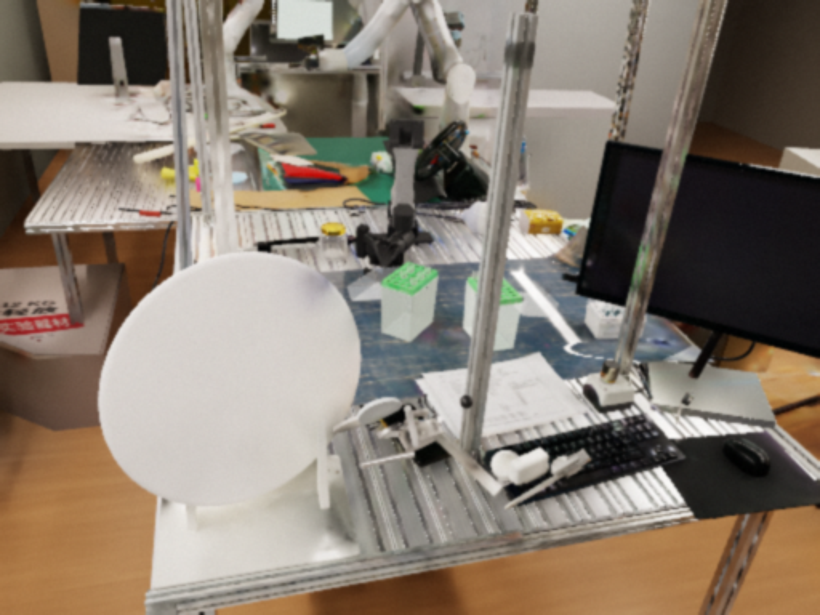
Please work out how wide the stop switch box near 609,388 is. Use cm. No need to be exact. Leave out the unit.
9
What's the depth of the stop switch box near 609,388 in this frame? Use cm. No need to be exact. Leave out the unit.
137
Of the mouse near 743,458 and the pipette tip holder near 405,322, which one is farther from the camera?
pipette tip holder
